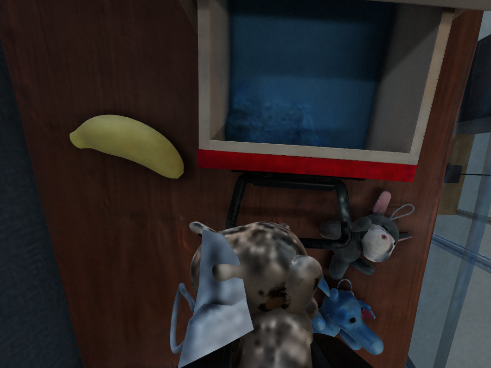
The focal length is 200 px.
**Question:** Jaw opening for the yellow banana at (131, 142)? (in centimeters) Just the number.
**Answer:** 3.2

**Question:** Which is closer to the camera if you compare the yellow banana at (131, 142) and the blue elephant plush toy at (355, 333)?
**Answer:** yellow banana

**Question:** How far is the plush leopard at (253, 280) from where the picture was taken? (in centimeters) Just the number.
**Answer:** 6.5

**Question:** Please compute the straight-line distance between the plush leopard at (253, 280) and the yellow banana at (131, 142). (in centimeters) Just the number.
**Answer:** 15.6

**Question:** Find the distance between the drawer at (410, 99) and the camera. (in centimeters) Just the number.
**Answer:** 10.7

